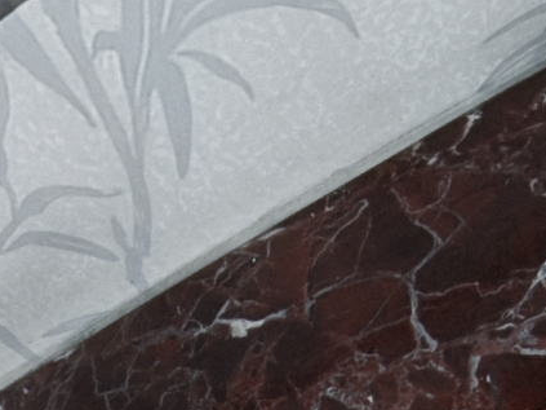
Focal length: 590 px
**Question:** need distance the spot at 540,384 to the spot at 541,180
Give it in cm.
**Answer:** 20.7 cm

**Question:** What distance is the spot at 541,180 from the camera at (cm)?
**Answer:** 52.2 cm

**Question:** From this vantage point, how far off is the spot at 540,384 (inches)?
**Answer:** 16.2 in

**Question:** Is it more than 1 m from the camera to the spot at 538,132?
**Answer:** nope

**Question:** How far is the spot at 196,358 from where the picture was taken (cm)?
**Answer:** 59.4 cm

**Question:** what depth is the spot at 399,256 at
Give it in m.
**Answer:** 0.550 m

